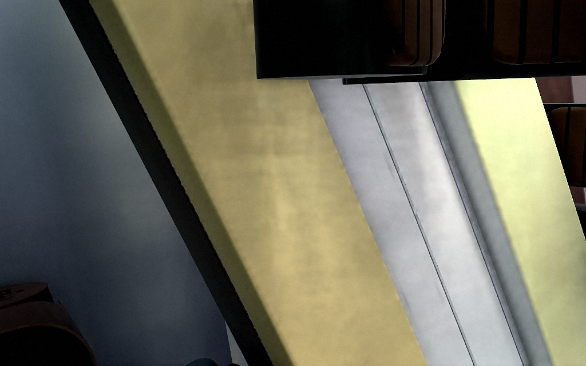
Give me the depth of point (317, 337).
3.4 inches
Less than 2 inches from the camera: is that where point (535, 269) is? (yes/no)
no
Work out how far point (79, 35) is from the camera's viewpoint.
3.5 inches
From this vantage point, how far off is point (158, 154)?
3.4 inches
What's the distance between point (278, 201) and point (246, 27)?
1.1 inches
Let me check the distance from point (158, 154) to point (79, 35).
1.0 inches
